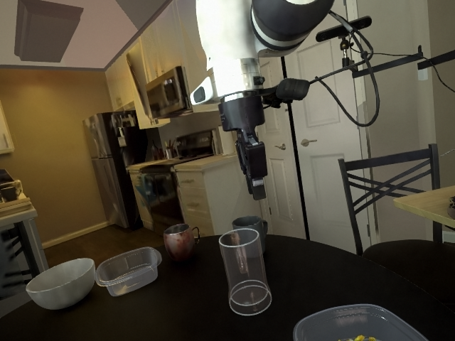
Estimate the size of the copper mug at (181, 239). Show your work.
Physical span: about 12.3 cm
Edges: (181, 223), (181, 261)
Span in the image = 261 - 223 = 38 px
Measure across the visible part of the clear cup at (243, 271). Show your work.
Physical span: about 8.2 cm
Edges: (226, 275), (265, 268)
Span in the image = sqrt((265 - 226)^2 + (275 - 268)^2) = 40 px
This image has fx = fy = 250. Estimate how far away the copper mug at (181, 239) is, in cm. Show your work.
Depth = focal length * physical span / span in the image = 250 * 12.3 / 38 = 80.9 cm
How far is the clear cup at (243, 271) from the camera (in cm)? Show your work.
Depth = focal length * physical span / span in the image = 250 * 8.2 / 40 = 51.2 cm
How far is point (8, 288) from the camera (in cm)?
113.2
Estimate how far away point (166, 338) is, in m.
0.491
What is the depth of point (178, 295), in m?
0.623
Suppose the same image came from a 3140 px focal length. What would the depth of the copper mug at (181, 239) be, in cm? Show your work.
Depth = focal length * physical span / span in the image = 3140 * 12.3 / 38 = 1016.4 cm
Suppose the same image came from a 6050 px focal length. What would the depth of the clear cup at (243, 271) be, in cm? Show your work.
Depth = focal length * physical span / span in the image = 6050 * 8.2 / 40 = 1240.2 cm
